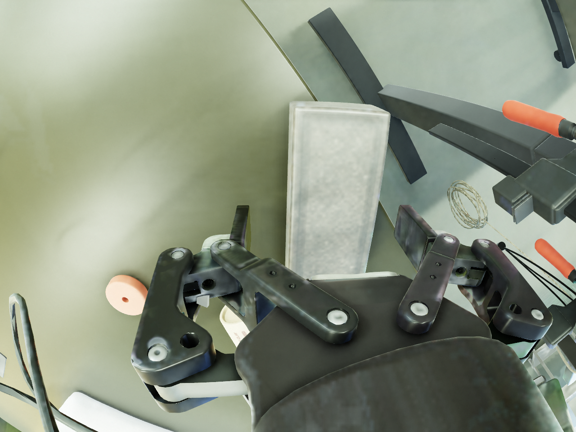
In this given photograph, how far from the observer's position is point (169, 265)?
0.104 meters

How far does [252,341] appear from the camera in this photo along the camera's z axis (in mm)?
78

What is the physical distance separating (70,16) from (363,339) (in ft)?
0.737

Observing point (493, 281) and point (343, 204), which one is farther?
point (343, 204)

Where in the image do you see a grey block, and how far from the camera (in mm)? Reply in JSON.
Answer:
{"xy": [341, 178], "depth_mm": 154}

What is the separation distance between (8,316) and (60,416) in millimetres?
276

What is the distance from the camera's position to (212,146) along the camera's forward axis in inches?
6.67

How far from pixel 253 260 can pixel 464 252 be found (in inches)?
3.77

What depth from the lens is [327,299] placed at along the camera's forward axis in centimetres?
8.5

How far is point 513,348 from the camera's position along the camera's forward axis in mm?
78

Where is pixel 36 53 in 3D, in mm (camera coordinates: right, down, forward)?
(-165, -106, 124)

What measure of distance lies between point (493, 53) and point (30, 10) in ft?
3.981

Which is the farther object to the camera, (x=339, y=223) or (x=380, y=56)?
(x=380, y=56)

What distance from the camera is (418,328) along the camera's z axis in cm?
7.6

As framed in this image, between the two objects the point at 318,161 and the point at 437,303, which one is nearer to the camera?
the point at 437,303

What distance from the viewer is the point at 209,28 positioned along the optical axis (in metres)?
0.137

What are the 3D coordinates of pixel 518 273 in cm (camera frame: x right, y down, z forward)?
(9.7, 2.4, 9.7)

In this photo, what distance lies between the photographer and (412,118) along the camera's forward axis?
0.608 m

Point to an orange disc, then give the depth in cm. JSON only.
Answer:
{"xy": [132, 301], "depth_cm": 20.9}
